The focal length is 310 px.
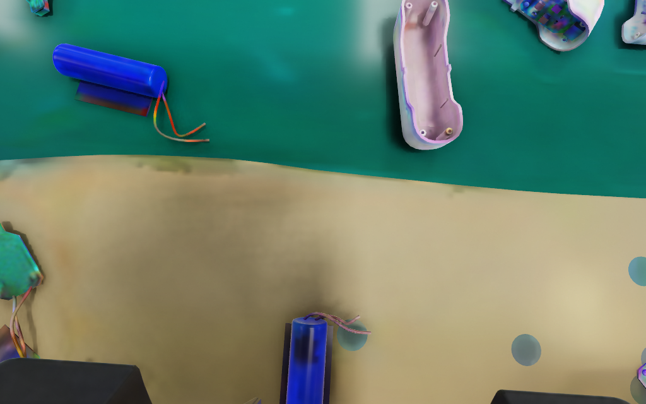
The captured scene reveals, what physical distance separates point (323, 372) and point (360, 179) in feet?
0.344

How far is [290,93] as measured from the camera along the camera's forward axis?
0.203 meters

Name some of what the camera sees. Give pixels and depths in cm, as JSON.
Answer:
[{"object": "pink shell", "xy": [417, 38], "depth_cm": 20.6}, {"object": "blue battery", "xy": [317, 338], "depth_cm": 15.6}]

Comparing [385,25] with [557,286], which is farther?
[385,25]

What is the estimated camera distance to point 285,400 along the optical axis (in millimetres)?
168

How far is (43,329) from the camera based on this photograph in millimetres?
169

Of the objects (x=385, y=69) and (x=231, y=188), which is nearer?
(x=231, y=188)

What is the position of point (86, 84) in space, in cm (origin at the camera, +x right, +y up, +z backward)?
(-14.9, 7.4, -19.8)

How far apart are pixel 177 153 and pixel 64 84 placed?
85 millimetres

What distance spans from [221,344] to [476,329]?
142 mm

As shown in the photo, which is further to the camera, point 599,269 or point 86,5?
point 86,5

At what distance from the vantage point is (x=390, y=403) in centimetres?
17.0

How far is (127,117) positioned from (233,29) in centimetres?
8.8

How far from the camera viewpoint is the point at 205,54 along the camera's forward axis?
205mm

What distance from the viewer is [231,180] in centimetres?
18.3

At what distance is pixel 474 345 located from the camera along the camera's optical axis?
6.91 inches

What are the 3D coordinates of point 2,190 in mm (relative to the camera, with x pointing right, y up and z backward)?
(-181, 7, -178)

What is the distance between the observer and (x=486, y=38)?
0.699 feet
